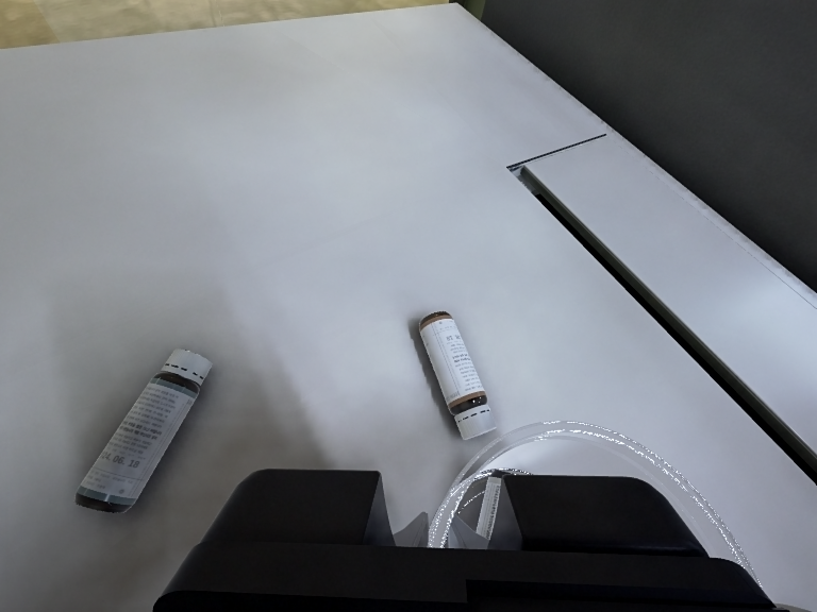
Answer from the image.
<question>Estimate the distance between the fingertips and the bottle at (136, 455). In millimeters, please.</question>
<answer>Straight-line range from the fingertips to the bottle at (136, 455): 144 millimeters.</answer>
